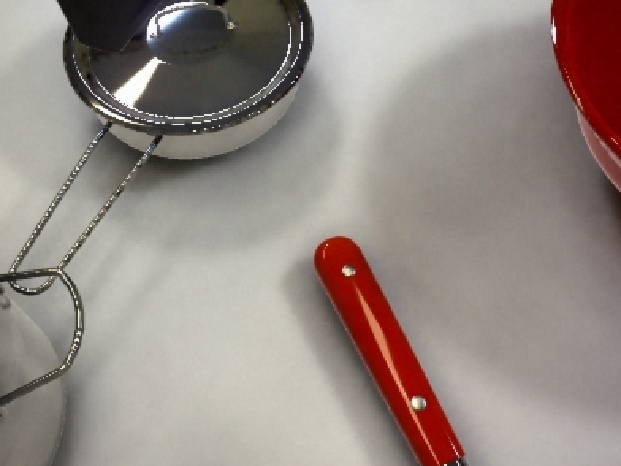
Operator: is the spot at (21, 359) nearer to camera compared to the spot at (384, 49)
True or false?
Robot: true
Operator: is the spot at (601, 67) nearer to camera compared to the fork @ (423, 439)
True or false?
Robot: false
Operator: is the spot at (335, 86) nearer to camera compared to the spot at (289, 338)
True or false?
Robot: false
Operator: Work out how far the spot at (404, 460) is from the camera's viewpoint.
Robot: about 22.9cm
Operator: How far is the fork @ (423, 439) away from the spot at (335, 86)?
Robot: about 15.3cm
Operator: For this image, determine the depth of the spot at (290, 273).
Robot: about 26.2cm
